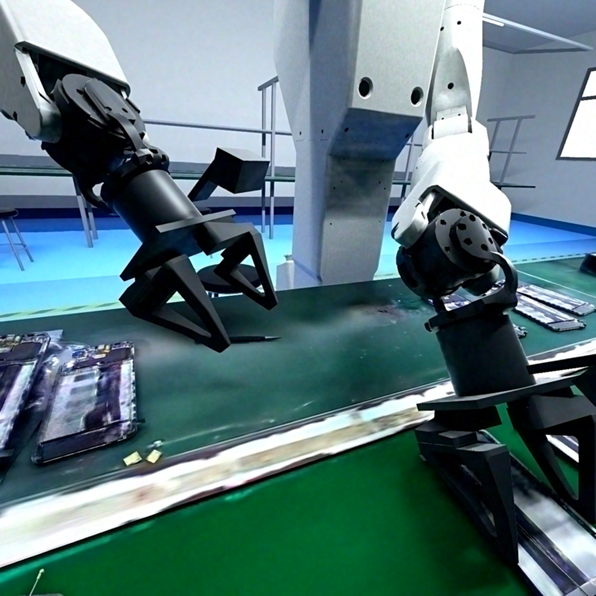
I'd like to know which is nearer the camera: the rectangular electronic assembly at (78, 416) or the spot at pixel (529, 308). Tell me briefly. Looks like the rectangular electronic assembly at (78, 416).
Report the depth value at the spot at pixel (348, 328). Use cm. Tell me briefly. 47.9 centimetres, roughly.
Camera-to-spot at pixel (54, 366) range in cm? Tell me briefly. I'd estimate 35.0 centimetres.
